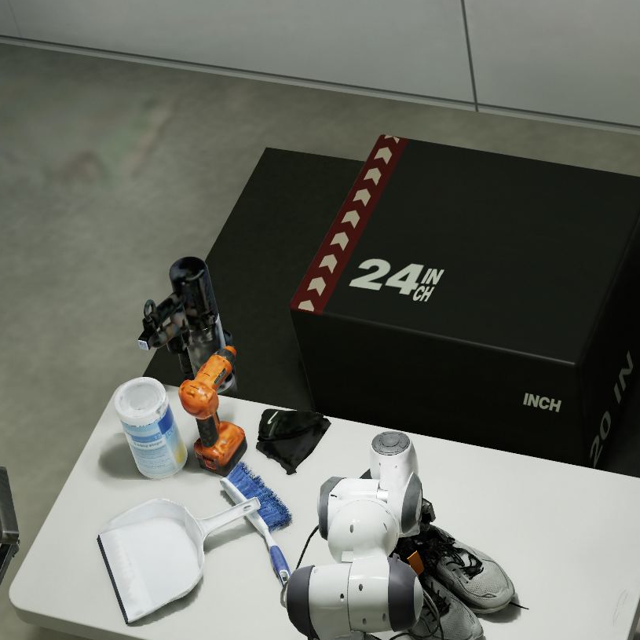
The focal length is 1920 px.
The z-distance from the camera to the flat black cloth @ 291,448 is 3.98 m.
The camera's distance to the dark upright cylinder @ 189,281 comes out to 3.92 m.
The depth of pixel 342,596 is 3.00 m.
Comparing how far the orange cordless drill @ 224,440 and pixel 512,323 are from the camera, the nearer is the orange cordless drill @ 224,440.
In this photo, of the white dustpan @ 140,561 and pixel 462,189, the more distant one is pixel 462,189.
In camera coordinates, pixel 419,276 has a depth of 4.75 m.
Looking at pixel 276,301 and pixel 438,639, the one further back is pixel 276,301.
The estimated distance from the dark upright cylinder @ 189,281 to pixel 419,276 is 0.98 m.
